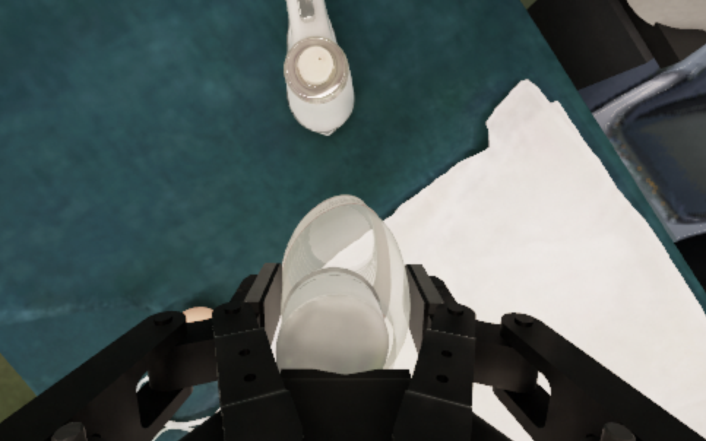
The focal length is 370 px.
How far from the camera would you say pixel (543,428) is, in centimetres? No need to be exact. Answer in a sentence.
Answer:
From the viewpoint of this photo, pixel (543,428) is 9 cm away.
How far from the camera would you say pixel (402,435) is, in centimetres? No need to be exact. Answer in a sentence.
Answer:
From the viewpoint of this photo, pixel (402,435) is 6 cm away.
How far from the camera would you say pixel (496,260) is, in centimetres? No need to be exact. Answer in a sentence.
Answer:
From the viewpoint of this photo, pixel (496,260) is 43 cm away.
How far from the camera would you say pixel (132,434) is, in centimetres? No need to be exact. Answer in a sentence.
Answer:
From the viewpoint of this photo, pixel (132,434) is 9 cm away.
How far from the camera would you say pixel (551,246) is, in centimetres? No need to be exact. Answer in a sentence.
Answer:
From the viewpoint of this photo, pixel (551,246) is 44 cm away.
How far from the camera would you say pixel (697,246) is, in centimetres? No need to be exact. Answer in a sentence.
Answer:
From the viewpoint of this photo, pixel (697,246) is 66 cm away.
